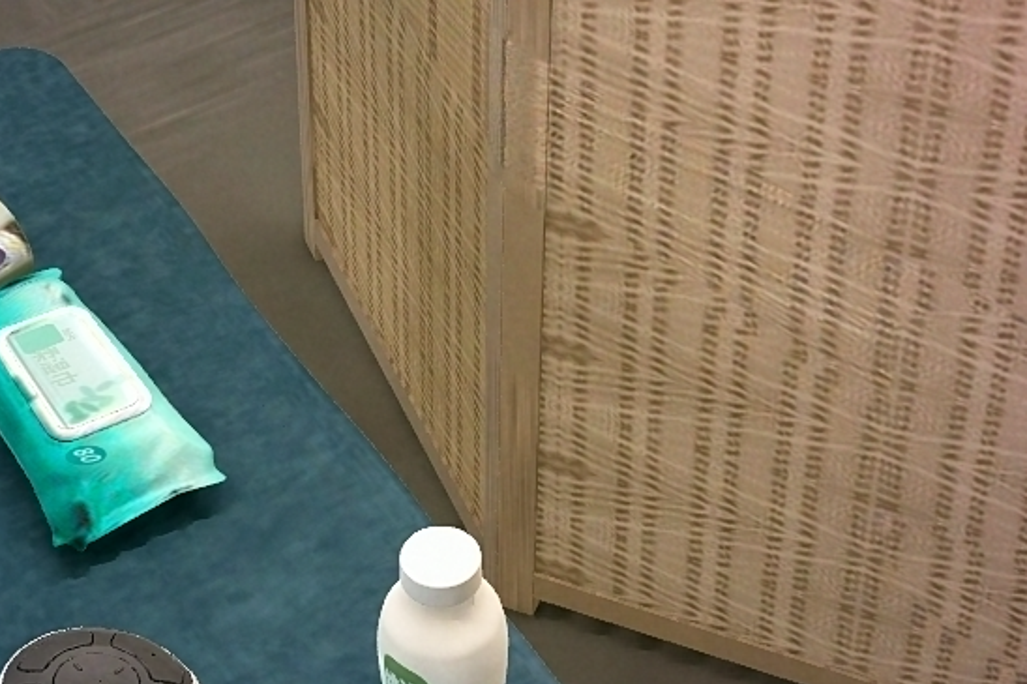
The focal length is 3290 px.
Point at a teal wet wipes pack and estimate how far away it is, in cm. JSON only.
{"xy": [57, 431], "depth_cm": 190.4}
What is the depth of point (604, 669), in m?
2.801
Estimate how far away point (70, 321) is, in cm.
196.3
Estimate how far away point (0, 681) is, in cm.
120.0
